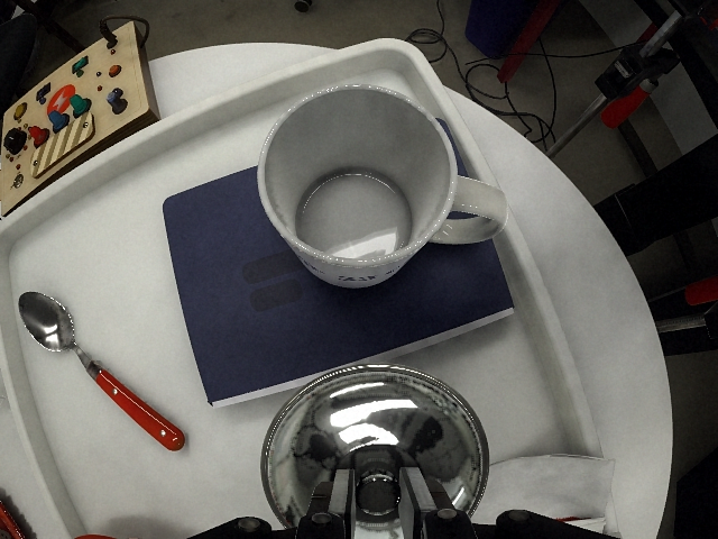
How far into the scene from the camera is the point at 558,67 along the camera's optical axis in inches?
45.79

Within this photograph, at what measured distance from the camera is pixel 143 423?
0.735ft

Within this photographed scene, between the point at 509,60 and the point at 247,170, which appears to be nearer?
the point at 247,170

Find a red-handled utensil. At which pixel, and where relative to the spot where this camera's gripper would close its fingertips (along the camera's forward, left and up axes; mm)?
(35,314), offset (111, 286, 44)

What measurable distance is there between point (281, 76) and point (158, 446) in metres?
0.30

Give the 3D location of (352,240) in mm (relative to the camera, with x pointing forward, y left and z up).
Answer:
(229, 4, 18)

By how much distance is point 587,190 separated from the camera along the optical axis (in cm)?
106.8

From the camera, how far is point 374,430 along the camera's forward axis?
12.7 centimetres

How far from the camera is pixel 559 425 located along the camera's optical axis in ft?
0.78

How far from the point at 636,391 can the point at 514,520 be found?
27.0 centimetres

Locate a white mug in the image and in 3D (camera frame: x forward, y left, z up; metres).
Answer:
(356,142), at (0.199, 0.002, 0.071)

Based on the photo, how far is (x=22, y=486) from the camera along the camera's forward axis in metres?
0.22

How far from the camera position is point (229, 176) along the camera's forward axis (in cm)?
23.9

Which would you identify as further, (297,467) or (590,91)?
(590,91)

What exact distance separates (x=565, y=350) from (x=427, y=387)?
148 millimetres

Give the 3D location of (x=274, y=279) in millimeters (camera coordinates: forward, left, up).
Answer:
(230, 53, -6)

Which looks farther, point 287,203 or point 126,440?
point 126,440

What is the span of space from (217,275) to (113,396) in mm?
131

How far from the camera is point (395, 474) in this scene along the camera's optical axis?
12.4 centimetres
